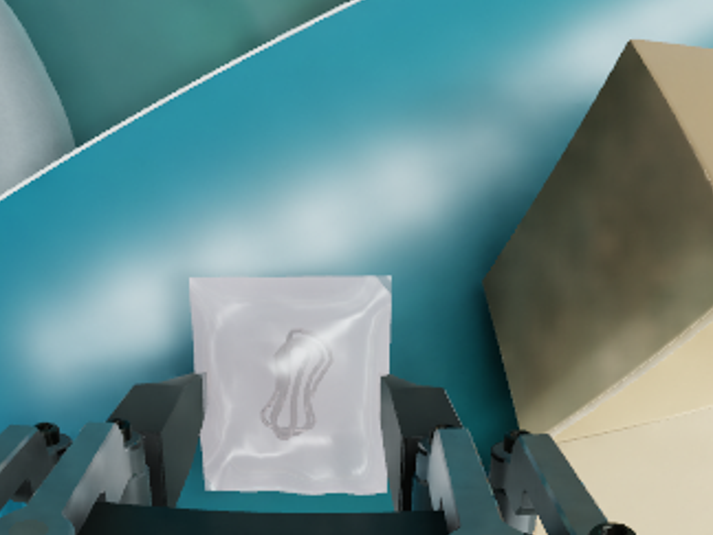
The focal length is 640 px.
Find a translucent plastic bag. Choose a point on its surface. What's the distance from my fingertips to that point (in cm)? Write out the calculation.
Where the fingertips would meet: pixel (293, 386), depth ≈ 17.3 cm
Translucent plastic bag: pixel (322, 344), depth ≈ 15.3 cm
Forward = object depth - fingertip depth = 15.3 - 17.3 = -2.0 cm
Right of the fingertips ≈ 0.8 cm
Down from the fingertips ≈ -1.6 cm
Total distance = √(forward² + right² + down²) = √((-2.0)² + 0.8² + (-1.6)²) = 2.7 cm
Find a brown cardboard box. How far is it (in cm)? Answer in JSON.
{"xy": [672, 364], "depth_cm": 18.4}
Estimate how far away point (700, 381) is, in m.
0.181
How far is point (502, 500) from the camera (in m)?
0.099
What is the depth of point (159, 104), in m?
0.180
